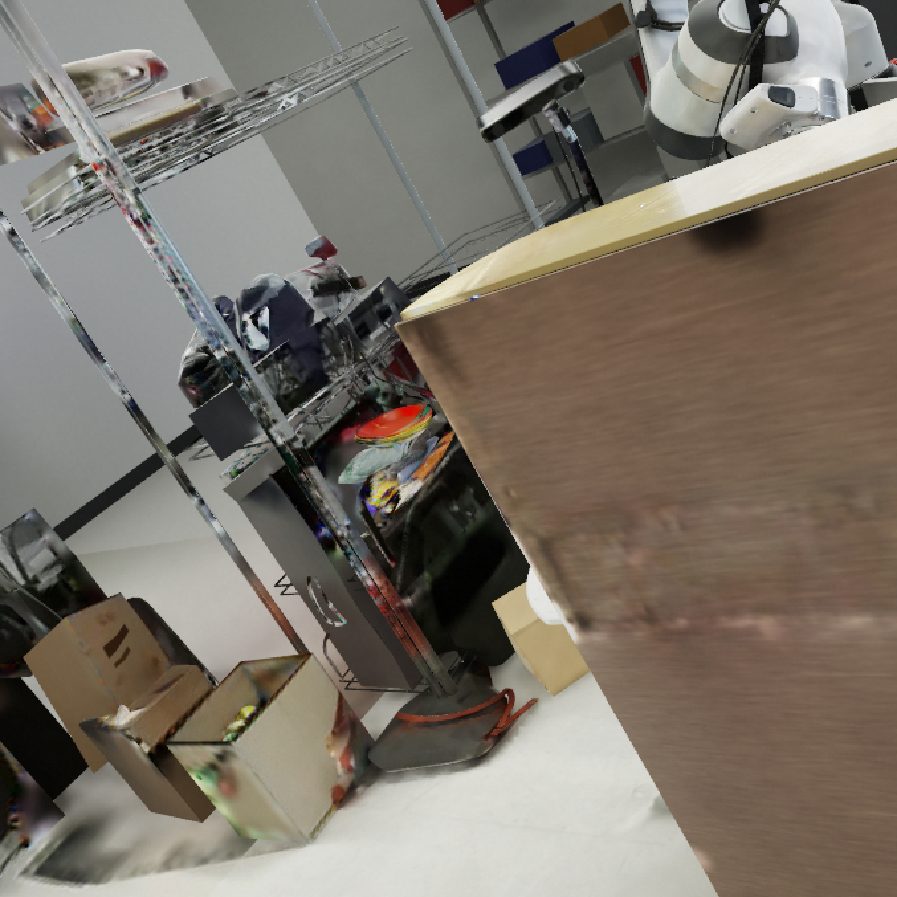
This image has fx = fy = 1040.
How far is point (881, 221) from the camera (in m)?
0.782
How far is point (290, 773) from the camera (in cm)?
214.3
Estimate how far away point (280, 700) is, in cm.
214.7
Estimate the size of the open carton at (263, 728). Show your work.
True size ≈ 39.4 cm
Edges: (223, 679), (331, 813)
Apparent size = √((331 − 223)² + (813 − 679)²) = 172 px
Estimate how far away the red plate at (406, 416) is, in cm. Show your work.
True size ≈ 16.4 cm
Edges: (356, 435), (431, 410)
Apparent size = √((431 − 356)² + (435 − 410)²) = 79 px
Depth = focal length × true size / apparent size = 1040 × 16.4 / 79 = 215.9 cm
